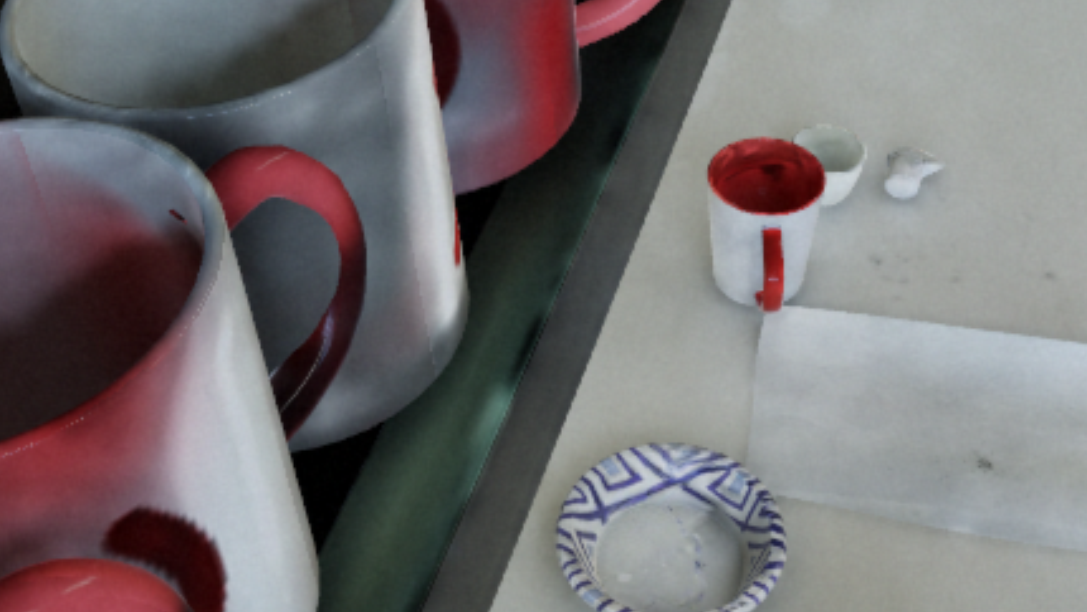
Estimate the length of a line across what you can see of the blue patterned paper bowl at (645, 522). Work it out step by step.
True size ≈ 15.2 cm
Edges: (554, 538), (786, 538)
Size in pixels = 786 - 554 = 232 px
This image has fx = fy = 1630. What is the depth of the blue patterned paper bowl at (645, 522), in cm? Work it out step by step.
Depth = focal length × true size / size in pixels = 1630 × 15.2 / 232 = 106.8 cm
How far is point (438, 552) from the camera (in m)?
0.330
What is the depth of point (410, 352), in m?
0.346
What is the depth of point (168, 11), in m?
0.361
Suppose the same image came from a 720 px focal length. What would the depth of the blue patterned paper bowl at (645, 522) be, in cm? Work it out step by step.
Depth = focal length × true size / size in pixels = 720 × 15.2 / 232 = 47.2 cm
